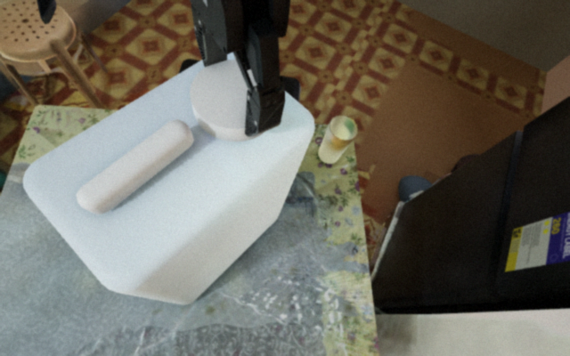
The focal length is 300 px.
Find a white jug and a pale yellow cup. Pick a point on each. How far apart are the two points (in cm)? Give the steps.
White jug: at (106, 182), depth ≈ 27.3 cm
Pale yellow cup: at (345, 135), depth ≈ 74.6 cm
Gap across the image ≈ 32.6 cm
Depth gap = 74.6 − 27.3 = 47.3 cm
Straight-line distance = √(gap across the image² + depth gap²) = √(32.6² + 47.3²) = 57.4 cm
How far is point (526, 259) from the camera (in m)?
0.625
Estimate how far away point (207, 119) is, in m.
0.317
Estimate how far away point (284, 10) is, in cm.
22.5
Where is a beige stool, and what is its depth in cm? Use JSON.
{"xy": [21, 19], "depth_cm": 118.1}
